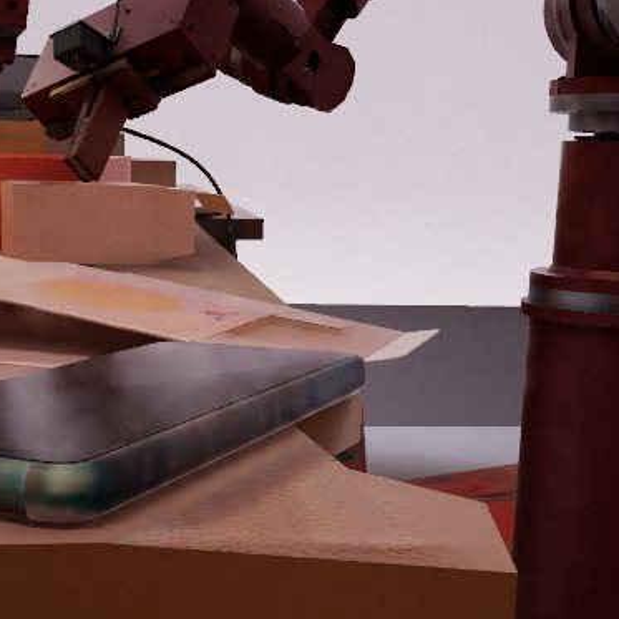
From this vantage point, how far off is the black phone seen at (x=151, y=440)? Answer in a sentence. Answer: The range from the camera to the black phone seen at (x=151, y=440) is 24.4 cm.
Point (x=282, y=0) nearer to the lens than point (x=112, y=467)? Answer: nope
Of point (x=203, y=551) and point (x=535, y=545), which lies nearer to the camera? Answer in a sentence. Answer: In the depth comparison of point (x=203, y=551) and point (x=535, y=545), the closer one is point (x=203, y=551).
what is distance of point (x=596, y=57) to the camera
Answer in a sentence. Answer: The depth of point (x=596, y=57) is 94.9 cm.
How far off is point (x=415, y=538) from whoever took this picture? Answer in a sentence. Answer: The distance from the camera to point (x=415, y=538) is 22.3 cm.
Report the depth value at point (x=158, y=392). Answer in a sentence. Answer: Point (x=158, y=392) sits 29.2 cm from the camera.
